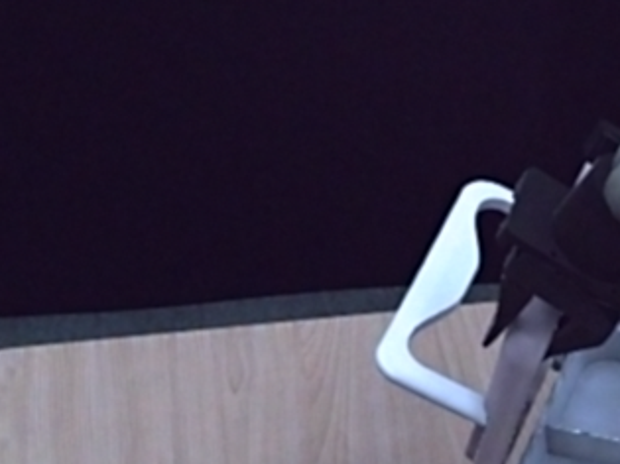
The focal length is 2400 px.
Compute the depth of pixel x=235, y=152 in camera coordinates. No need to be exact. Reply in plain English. The depth is 280 cm.
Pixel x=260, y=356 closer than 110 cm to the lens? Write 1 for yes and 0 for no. 0
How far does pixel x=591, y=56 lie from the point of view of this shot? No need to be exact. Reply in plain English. About 275 cm.
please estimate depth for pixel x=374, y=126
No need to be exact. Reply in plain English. Approximately 280 cm.
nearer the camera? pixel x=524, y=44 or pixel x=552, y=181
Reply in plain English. Pretty sure it's pixel x=552, y=181.
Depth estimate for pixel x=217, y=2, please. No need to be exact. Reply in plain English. The depth is 270 cm.
